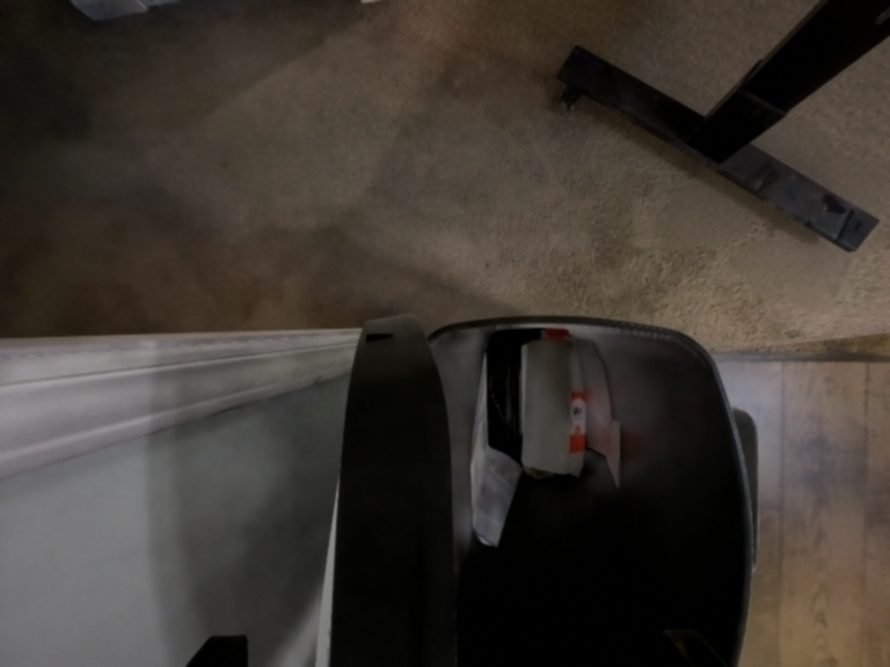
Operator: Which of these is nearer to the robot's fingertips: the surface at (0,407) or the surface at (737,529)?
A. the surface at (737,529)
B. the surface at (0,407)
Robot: B
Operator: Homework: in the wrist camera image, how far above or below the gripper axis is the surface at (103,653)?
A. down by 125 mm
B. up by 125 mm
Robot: A
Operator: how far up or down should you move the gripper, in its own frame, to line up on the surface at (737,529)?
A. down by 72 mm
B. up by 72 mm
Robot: A
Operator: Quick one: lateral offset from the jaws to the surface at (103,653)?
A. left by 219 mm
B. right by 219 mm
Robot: A
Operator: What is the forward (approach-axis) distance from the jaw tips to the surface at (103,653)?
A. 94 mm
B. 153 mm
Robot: B
